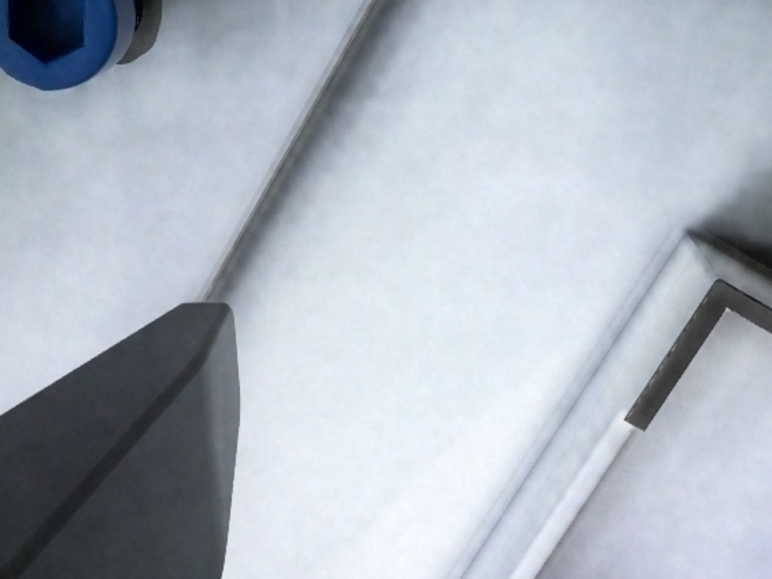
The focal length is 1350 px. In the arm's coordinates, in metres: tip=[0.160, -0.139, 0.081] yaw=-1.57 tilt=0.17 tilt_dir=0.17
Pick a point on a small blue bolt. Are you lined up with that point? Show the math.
Small blue bolt: pixel (84, 10)
Going straight down, the gripper lands at: (521, 229)
Gap right in the image ≈ -0.040 m
Gap up in the image ≈ 0.028 m
Image right, in the arm's axes = (cos(yaw), sin(yaw)) = (cos(-1.57), sin(-1.57)) = (0.001, -1.000)
Image up, in the arm's axes = (-sin(yaw), cos(yaw)) = (1.000, 0.001)
Move = gap right × image right + gap up × image up = -0.040 × (0.001, -1.000) + 0.028 × (1.000, 0.001) = (0.028, 0.040) m
Target = tip + move = (0.160, -0.139) + (0.028, 0.040) = (0.188, -0.099) m
Length of the move = √(0.028² + 0.040²) = 0.049 m
Lined up (within 0.02 m)? 0.049 ≥ 0.02, so no
